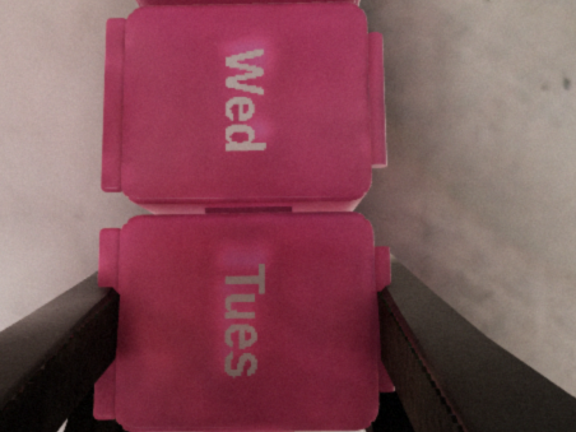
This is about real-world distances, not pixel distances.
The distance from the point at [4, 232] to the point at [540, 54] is 11.4 cm.
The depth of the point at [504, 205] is 10.4 cm.
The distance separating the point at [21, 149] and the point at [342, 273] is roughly 7.9 cm.
